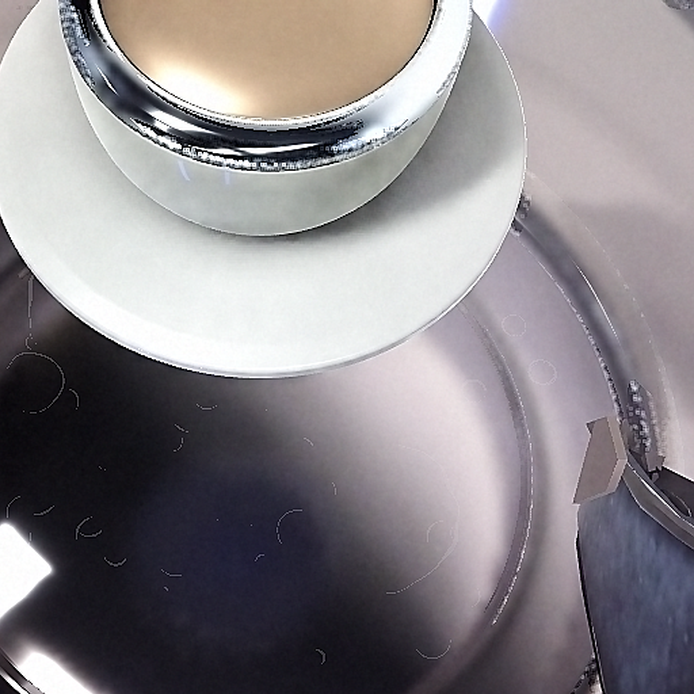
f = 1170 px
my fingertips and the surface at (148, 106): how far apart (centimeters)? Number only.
4.5

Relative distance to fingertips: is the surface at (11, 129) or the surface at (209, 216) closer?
surface at (209, 216)

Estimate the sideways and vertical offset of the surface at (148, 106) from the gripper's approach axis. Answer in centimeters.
0.5 to the left and 2.4 up

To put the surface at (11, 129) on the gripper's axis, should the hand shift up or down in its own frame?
up

